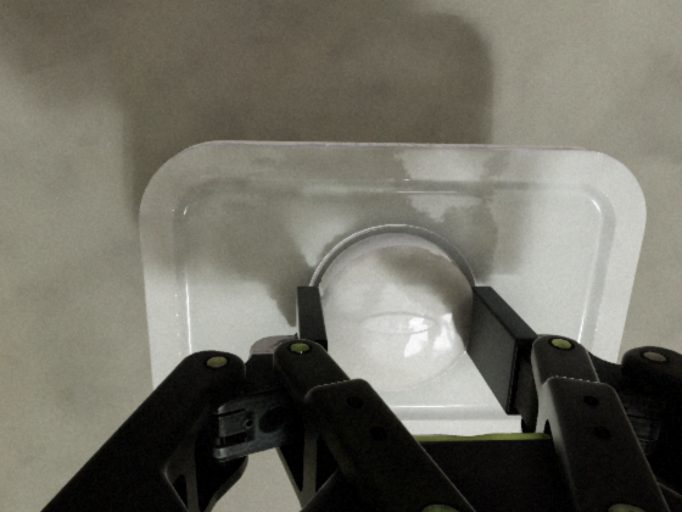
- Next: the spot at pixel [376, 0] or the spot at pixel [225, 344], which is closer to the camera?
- The spot at pixel [225, 344] is in front.
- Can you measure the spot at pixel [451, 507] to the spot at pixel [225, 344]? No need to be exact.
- Around 5 in.
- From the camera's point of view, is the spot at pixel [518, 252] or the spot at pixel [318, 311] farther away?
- That would be the spot at pixel [518, 252].
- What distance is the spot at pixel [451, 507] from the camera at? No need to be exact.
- 3 in, roughly.
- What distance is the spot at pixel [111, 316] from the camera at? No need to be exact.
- 11 in or so.
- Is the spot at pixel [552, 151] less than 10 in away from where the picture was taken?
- Yes
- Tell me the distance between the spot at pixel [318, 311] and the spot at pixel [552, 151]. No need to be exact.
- roughly 3 in
